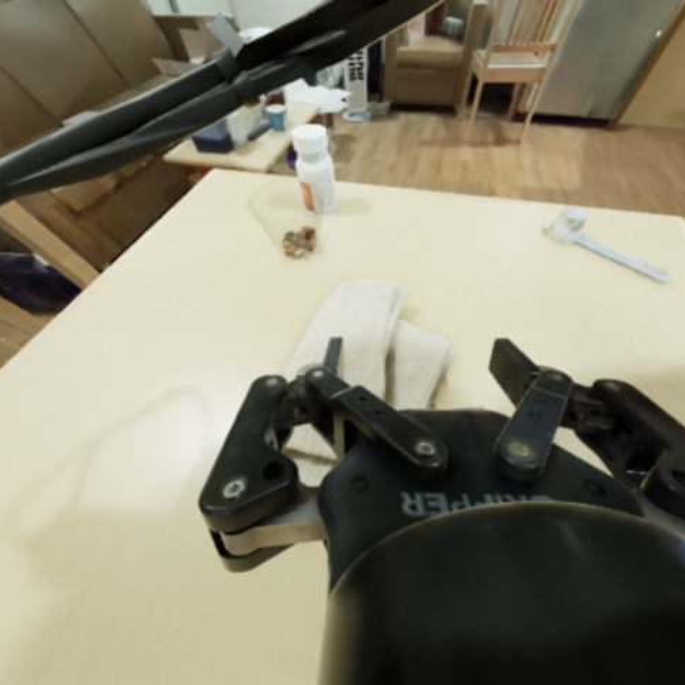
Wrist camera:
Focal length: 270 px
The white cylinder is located 30.9 cm from the end effector's fingertips.
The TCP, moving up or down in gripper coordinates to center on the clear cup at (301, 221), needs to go 6.4 cm up.
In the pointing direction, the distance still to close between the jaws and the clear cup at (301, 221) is 16.7 cm.
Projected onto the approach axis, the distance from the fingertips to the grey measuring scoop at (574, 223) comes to 22.5 cm.
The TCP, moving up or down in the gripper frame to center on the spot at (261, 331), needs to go 4.2 cm down.
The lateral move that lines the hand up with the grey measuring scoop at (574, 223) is 22.8 cm right.
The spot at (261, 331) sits 18.7 cm from the gripper's fingertips.
